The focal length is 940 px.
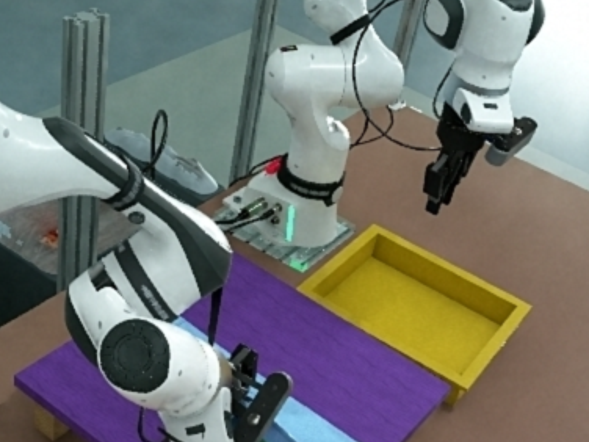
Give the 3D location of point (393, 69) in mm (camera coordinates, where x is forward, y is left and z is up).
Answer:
(1671, -177, 268)

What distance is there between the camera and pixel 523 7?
1.260 metres

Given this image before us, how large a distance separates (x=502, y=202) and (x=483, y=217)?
0.089 m

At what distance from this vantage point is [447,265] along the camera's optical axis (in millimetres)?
1782

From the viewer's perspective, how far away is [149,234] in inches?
37.47

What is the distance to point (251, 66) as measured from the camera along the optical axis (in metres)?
2.276

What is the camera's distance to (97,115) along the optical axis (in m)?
1.854

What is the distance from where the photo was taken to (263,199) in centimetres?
182.8

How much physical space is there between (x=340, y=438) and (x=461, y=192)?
3.138ft

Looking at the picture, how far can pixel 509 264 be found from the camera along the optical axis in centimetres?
193.3

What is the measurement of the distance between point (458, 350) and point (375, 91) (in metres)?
0.487

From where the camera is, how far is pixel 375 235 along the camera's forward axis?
5.979 feet

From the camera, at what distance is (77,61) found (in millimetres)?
1724

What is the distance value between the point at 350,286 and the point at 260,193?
25.4 centimetres

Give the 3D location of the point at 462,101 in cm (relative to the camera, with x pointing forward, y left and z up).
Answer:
(132.3, -23.8, 16.9)

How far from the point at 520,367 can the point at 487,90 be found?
592 millimetres

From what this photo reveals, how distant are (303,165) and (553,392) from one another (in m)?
0.611

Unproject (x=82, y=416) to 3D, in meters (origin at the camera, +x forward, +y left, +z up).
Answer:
(1.273, 0.290, -0.266)
